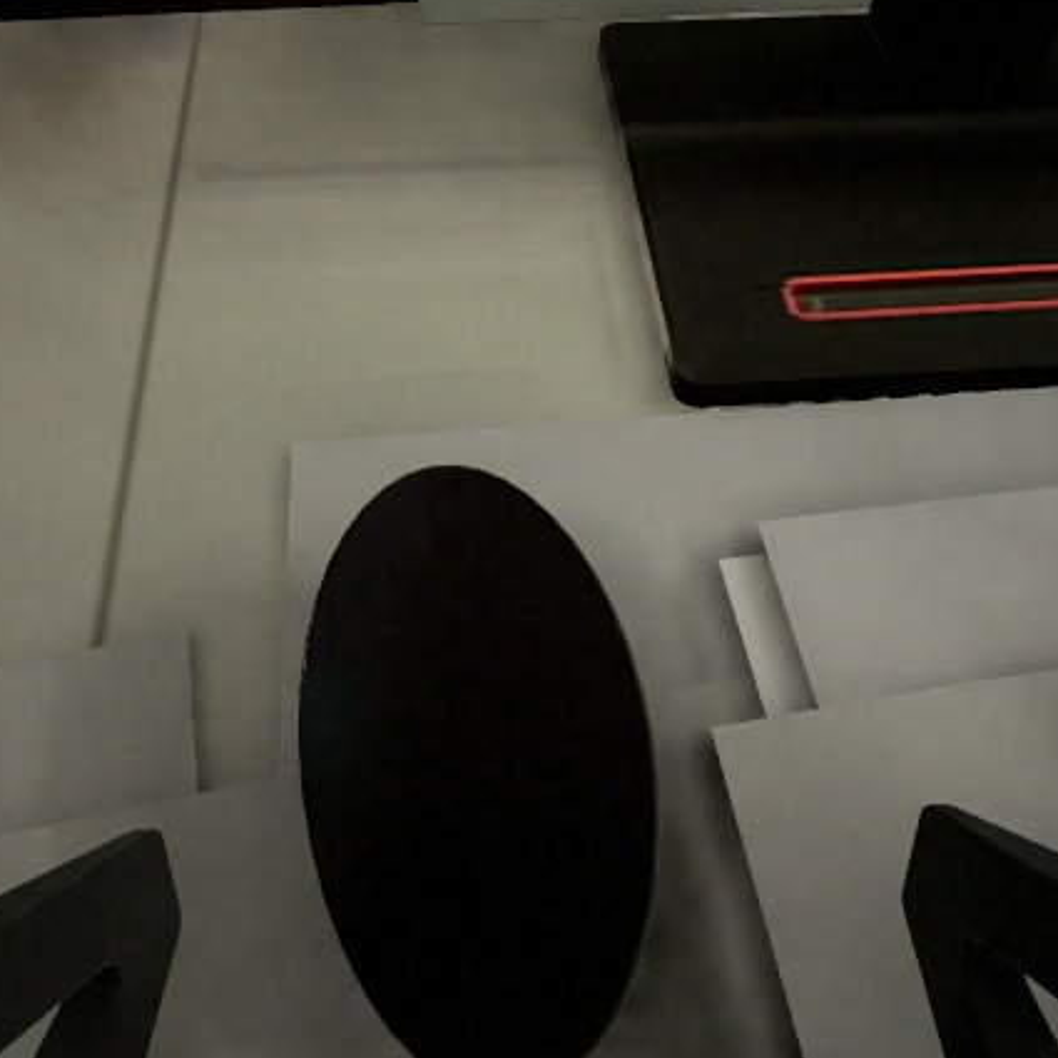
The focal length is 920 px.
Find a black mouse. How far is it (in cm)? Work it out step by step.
Location: (491, 636)
Edge pixels: (301, 782), (659, 782)
Apparent span = 659 − 301 = 358 px
True span ≈ 5.8 cm
Distance = focal length × true span / apparent span = 920 × 5.8 / 358 = 14.9 cm
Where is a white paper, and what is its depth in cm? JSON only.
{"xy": [1014, 606], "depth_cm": 19.1}
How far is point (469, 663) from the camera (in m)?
0.15
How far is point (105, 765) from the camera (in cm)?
18.5
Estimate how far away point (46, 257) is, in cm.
26.5
